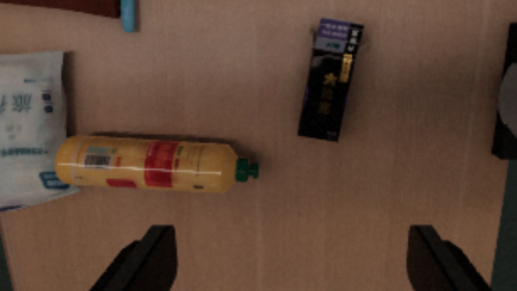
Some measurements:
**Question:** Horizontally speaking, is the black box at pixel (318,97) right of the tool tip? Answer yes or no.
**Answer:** Yes

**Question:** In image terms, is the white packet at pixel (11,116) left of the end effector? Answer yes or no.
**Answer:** Yes

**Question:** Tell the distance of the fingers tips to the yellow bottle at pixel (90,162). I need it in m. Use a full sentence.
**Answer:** The gap between the jaw tips and the yellow bottle at pixel (90,162) is about 0.344 m.

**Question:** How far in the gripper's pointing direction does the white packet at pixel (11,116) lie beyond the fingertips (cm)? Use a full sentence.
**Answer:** For the fingertips to be even with the white packet at pixel (11,116), the arm must advance 26.4 cm.

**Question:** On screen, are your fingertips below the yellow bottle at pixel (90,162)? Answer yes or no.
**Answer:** Yes.

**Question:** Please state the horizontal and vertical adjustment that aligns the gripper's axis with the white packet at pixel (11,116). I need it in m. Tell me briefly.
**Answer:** It's 0.332 m left and 0.020 m down.

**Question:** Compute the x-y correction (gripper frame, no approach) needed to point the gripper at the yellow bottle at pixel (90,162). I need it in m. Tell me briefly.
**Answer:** You'd move 0.233 m left and 0.069 m down.

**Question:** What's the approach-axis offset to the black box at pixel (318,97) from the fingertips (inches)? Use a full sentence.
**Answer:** Along where the gripper points, the separation between its tips and the black box at pixel (318,97) is 10.7 in.

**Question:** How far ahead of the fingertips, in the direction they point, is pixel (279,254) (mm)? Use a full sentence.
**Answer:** Along where the gripper points, the separation between its tips and pixel (279,254) is 306 mm.

